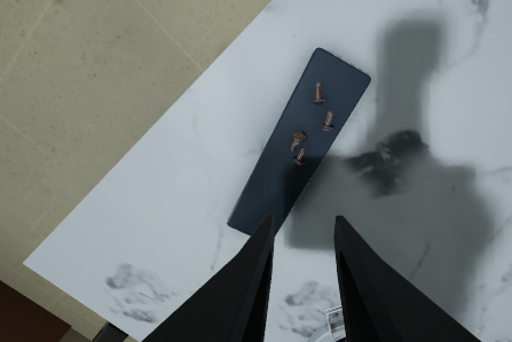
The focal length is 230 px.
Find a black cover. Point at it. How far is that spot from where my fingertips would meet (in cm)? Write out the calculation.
Where the fingertips would meet: at (304, 225), depth ~ 11.0 cm
Black cover: at (345, 87), depth ~ 11.9 cm
Ahead = object depth - fingertip depth = 11.9 - 11.0 = 0.9 cm
Right of the fingertips ~ 2.1 cm
Down from the fingertips ~ -6.7 cm
Straight-line distance = sqrt(ahead**2 + right**2 + down**2) = sqrt(0.9**2 + 2.1**2 + (-6.7)**2) = 7.1 cm
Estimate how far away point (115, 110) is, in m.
0.961
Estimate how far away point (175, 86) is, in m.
0.916
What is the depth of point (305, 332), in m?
0.197
